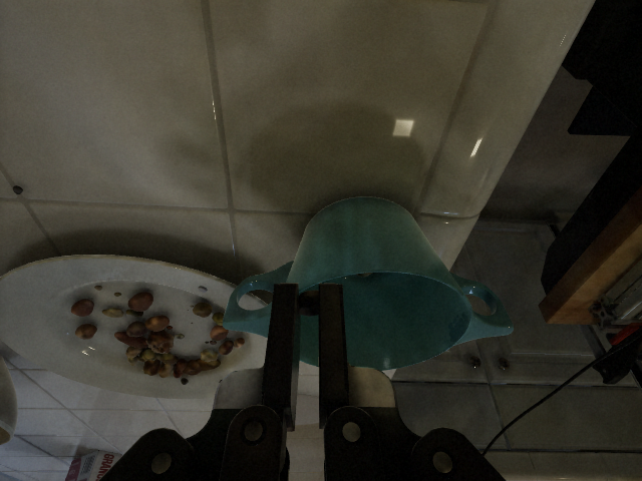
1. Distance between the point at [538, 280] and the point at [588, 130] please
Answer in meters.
0.578m.
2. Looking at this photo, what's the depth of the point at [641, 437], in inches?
34.9in.
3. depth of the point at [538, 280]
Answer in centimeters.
118.5cm.
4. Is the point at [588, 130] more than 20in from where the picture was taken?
Yep.
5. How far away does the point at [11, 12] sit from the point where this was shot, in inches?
5.4in.
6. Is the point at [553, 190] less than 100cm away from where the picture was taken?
Nope.
